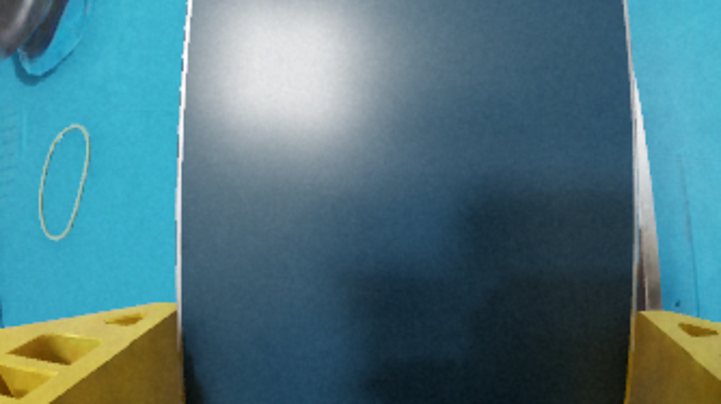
distance gripper fingertips→the dark rounded container at pixel (35, 18)?
(1) 20.5 cm (2) 47.1 cm (3) 31.1 cm
-> (1)
